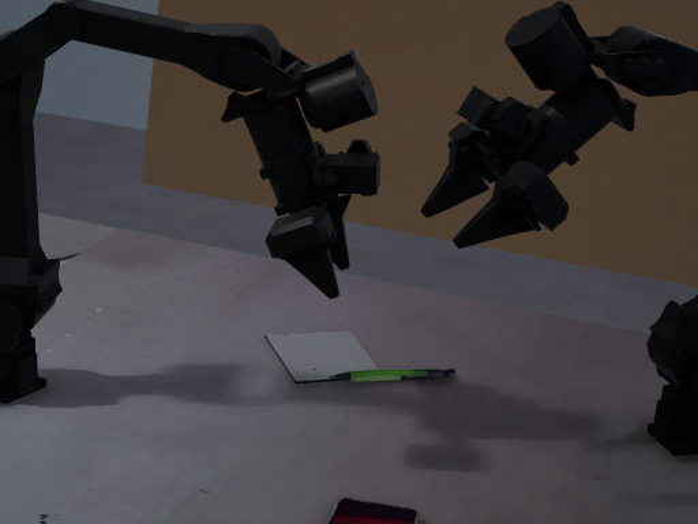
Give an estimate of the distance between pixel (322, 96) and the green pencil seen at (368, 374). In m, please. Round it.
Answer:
0.4
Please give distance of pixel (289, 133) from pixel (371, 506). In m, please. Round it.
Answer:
0.4
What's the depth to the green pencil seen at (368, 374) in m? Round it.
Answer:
1.5
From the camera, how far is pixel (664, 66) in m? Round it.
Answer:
1.2
